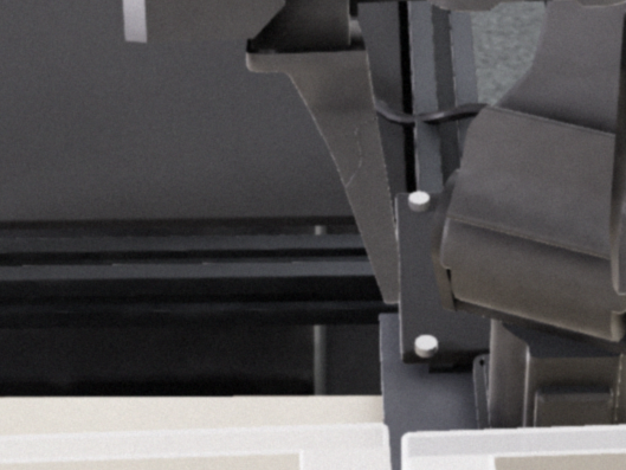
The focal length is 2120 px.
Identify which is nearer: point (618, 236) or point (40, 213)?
point (618, 236)

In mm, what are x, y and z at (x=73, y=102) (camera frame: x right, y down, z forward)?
(-119, -66, 1054)

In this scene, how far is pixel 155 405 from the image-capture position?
34.47 inches

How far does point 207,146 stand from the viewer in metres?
1.023

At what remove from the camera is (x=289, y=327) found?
4.070 ft

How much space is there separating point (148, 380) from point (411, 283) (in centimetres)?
35.3

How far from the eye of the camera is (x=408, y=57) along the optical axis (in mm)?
1727

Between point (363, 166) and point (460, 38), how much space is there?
0.524 m

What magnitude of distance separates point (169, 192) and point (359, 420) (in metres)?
0.183

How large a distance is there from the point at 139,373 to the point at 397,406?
38.5 centimetres

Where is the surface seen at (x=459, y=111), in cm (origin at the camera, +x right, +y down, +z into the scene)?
(6.7, -5.6, 97.1)

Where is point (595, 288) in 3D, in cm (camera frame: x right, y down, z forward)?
(9.6, 1.8, 72.4)

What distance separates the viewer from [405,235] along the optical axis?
916 mm

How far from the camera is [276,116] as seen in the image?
104.0 cm

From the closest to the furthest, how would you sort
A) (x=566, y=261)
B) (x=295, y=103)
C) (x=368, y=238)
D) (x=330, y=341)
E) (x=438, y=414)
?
(x=368, y=238), (x=566, y=261), (x=438, y=414), (x=295, y=103), (x=330, y=341)

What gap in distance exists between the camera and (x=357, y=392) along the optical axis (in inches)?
63.05

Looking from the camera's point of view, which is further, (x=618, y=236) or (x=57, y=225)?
(x=57, y=225)

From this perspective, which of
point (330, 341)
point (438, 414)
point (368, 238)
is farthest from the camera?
point (330, 341)

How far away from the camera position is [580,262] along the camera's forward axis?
724 mm

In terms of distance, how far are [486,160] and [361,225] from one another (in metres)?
0.200

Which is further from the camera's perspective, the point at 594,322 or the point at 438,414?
the point at 438,414

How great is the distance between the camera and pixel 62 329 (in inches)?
48.96

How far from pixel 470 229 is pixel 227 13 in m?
0.250
